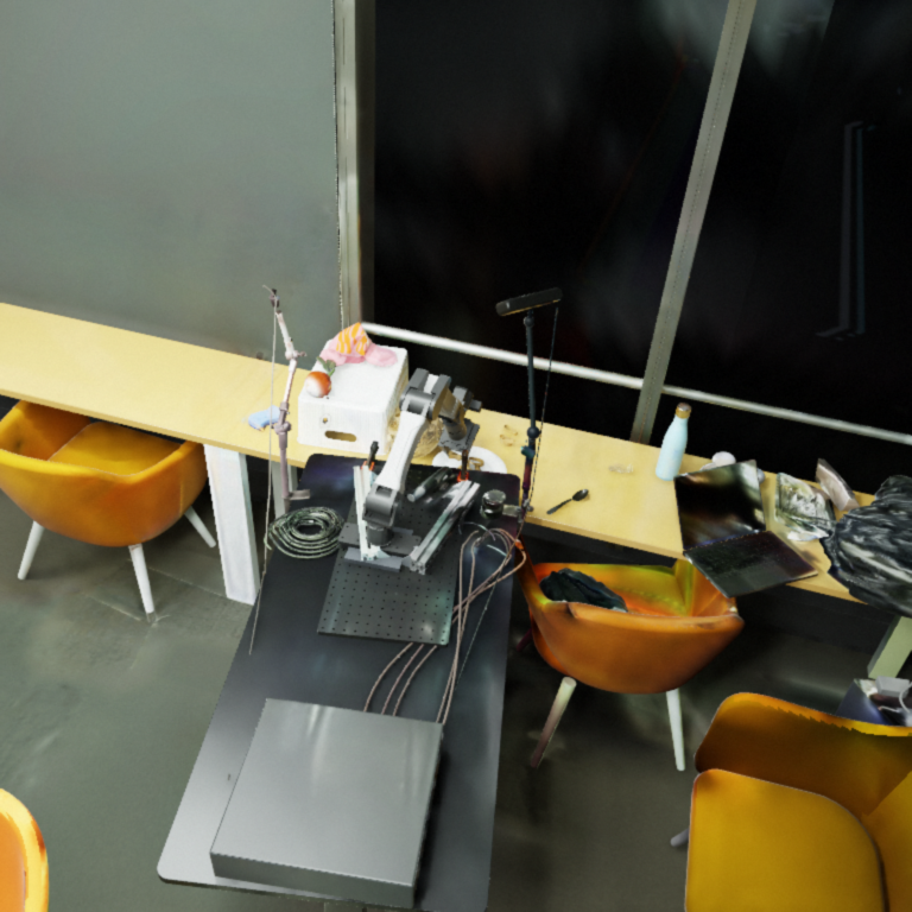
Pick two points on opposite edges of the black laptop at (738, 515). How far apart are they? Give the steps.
True size: about 38.0 cm
Endpoints: (726, 465), (757, 591)
Size in pixels = sqrt((757 - 726)^2 + (591 - 465)^2) = 130 px
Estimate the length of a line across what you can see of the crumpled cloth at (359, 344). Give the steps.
True size: about 12.8 cm
Endpoints: (359, 323), (359, 363)
Size in pixels = 363 - 323 = 40 px
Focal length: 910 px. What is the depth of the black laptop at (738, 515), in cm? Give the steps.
Depth = focal length * true size / size in pixels = 910 * 38.0 / 130 = 266.0 cm
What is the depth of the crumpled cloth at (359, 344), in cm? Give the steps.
Depth = focal length * true size / size in pixels = 910 * 12.8 / 40 = 291.2 cm
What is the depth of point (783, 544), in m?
2.591
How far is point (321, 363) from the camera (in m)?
2.816
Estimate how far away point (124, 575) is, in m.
3.340
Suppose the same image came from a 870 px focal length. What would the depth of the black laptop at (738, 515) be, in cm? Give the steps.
Depth = focal length * true size / size in pixels = 870 * 38.0 / 130 = 254.3 cm
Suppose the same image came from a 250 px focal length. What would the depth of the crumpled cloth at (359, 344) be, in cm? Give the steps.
Depth = focal length * true size / size in pixels = 250 * 12.8 / 40 = 80.0 cm
